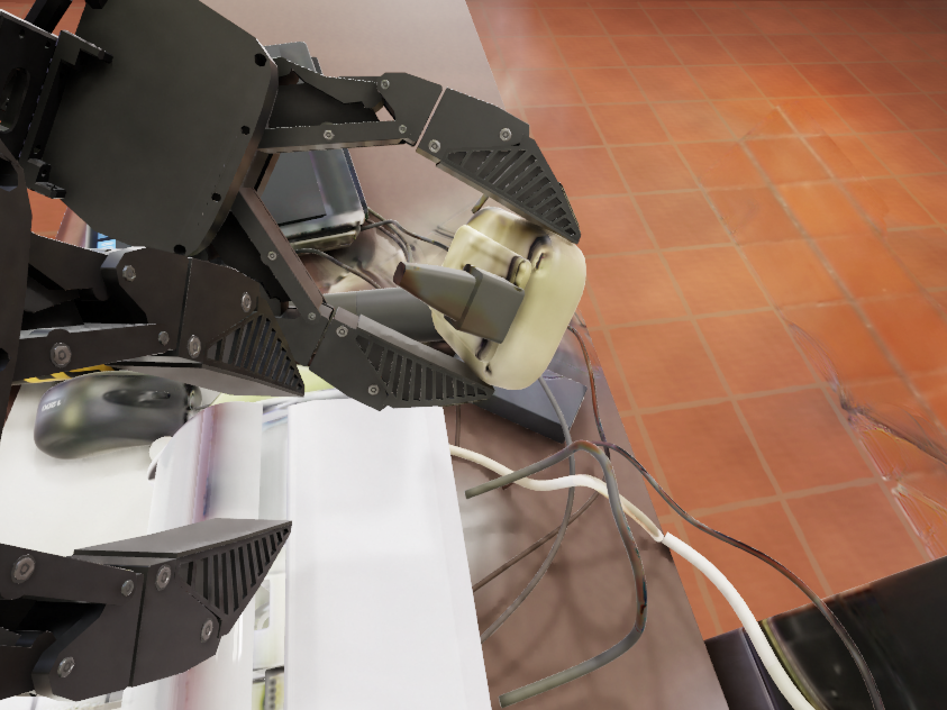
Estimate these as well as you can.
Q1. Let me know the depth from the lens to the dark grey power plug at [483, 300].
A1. Roughly 21.0 cm from the viewpoint.

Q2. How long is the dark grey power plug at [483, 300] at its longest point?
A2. It's 5.1 cm long.

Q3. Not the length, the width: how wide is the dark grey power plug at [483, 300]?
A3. 2.4 cm

